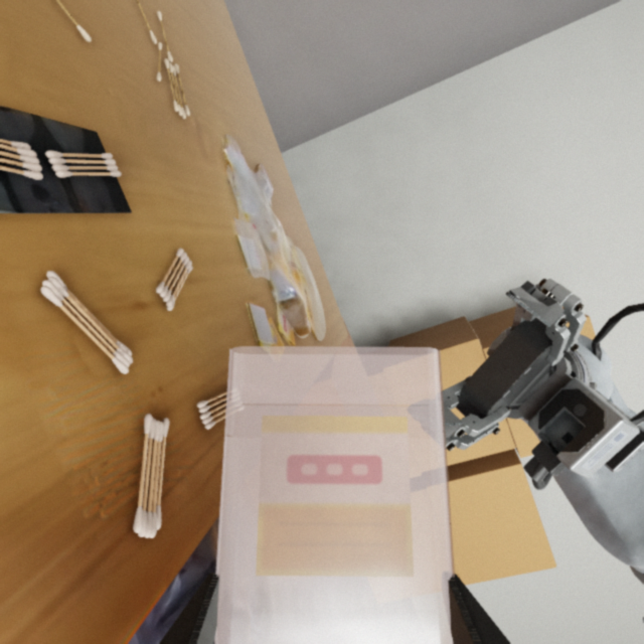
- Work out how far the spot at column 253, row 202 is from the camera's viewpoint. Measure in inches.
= 23.9
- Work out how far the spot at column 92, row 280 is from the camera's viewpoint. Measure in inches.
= 11.5
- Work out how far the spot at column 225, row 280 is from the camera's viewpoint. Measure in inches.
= 19.0
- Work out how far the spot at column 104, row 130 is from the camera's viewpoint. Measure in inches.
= 14.2
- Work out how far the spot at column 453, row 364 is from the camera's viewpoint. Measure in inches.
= 76.6
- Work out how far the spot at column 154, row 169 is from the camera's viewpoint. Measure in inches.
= 16.4
